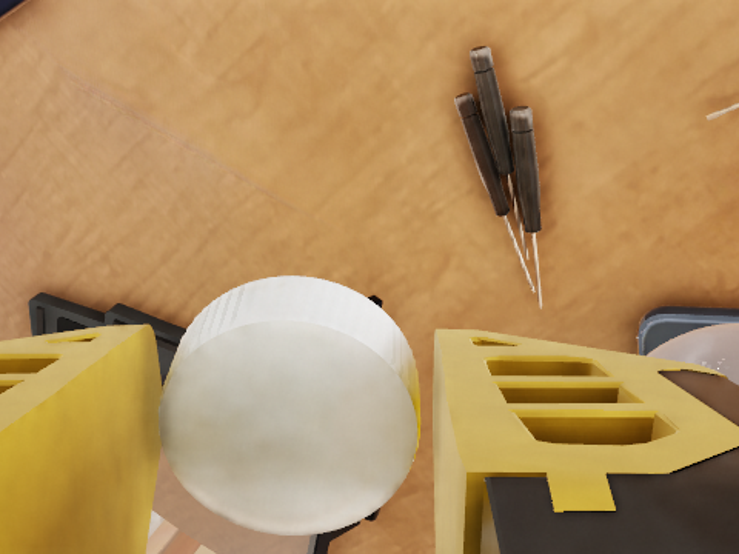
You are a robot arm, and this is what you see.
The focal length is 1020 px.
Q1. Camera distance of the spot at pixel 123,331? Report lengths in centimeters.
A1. I'd say 11.5cm.

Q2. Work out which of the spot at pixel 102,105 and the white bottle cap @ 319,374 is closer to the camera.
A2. The nearer one is the white bottle cap @ 319,374.

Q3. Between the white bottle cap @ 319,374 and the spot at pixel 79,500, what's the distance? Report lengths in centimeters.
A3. roughly 3.2cm

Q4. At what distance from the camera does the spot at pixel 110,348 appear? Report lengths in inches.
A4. About 4.1in from the camera.

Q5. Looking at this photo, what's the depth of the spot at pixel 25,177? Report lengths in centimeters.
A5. Roughly 47.7cm from the viewpoint.

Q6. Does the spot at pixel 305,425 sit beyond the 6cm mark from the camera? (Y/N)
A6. Y

